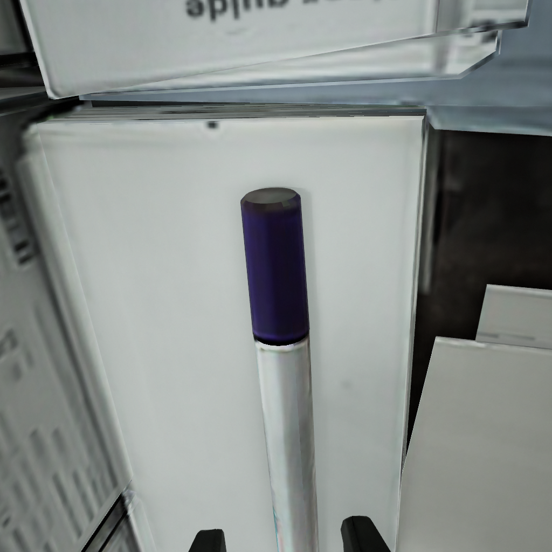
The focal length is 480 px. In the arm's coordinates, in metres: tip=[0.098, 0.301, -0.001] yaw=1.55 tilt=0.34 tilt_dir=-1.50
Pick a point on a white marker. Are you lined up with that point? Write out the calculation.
White marker: pixel (288, 368)
Going straight down, the gripper lands at: (324, 410)
Gap right in the picture ≈ -0.006 m
Gap up in the picture ≈ 0.022 m
Picture right, in the arm's axes = (cos(yaw), sin(yaw)) = (cos(1.55), sin(1.55)) = (0.021, 1.000)
Picture up, in the arm's axes = (-sin(yaw), cos(yaw)) = (-1.000, 0.021)
Move = gap right × picture right + gap up × picture up = -0.006 × (0.021, 1.000) + 0.022 × (-1.000, 0.021) = (-0.022, -0.006) m
New position = tip + move = (0.098, 0.301) + (-0.022, -0.006) = (0.076, 0.295) m
Length of the move = √((-0.022)² + (-0.006)²) = 0.023 m
Lined up (within 0.02 m)? 0.023 ≥ 0.02, so no
